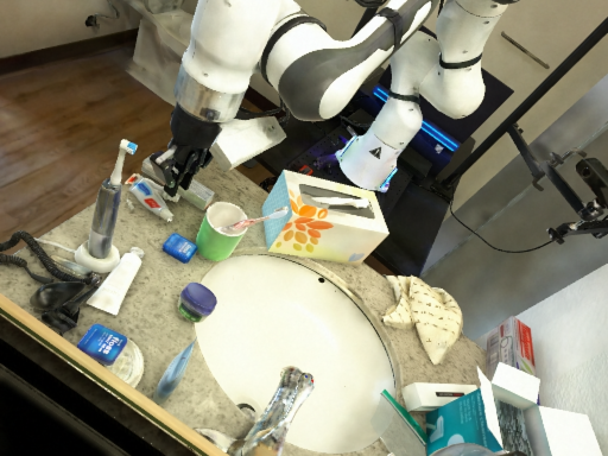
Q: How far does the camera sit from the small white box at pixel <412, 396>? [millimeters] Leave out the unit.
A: 709
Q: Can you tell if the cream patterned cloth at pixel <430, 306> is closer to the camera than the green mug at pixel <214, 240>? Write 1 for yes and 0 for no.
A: 0
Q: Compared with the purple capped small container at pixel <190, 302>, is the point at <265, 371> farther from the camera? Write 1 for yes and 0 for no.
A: 1
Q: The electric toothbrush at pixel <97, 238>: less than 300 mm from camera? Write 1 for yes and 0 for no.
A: 0
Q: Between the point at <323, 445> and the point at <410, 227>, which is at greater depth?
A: point at <410, 227>
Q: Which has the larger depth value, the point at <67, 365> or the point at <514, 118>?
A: point at <514, 118>
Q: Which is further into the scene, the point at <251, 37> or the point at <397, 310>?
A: point at <397, 310>
